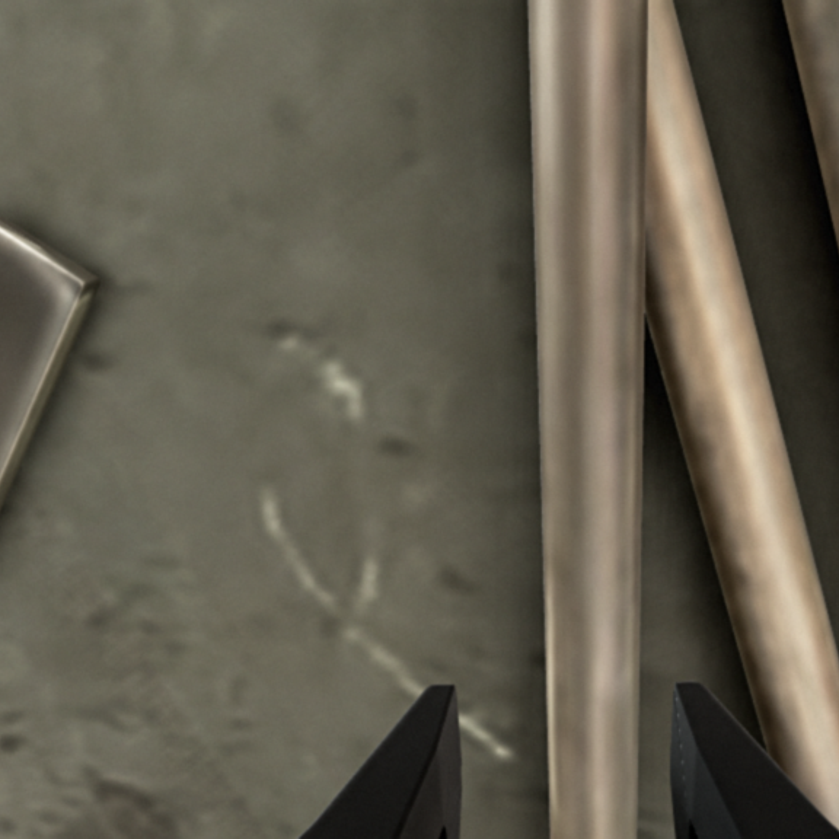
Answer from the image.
In its own camera frame, must the tool tip rise or drop to point straight at the metal tube near (605, 316)? Reply in plain English. -> The answer is up.
In its own camera frame, must the tool tip rise or drop to point straight at pixel (143, 10)? Reply in plain English. -> The answer is up.
How far forward, along the gripper's axis, is pixel (296, 545) from the tips of the jaws? Reply in plain English. -> About 5.1 cm.
Can you see if pixel (143, 10) is left of the fingertips? -> Yes
